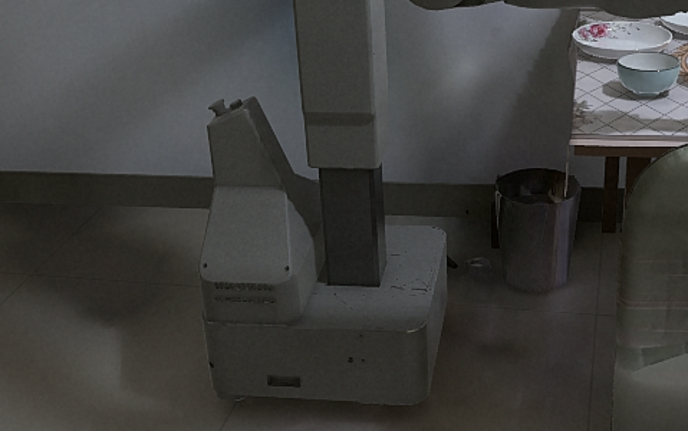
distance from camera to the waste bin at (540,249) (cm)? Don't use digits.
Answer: Two hundred seventy-four centimetres.
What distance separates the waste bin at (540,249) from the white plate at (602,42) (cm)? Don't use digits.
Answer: Sixty-six centimetres.
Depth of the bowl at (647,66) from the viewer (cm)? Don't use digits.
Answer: Two hundred three centimetres.
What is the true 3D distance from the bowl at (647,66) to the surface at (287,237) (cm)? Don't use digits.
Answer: Eighty-two centimetres.
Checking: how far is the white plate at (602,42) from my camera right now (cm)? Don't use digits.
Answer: Two hundred twenty-seven centimetres.
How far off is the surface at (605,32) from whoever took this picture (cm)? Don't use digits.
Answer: Two hundred thirty centimetres.
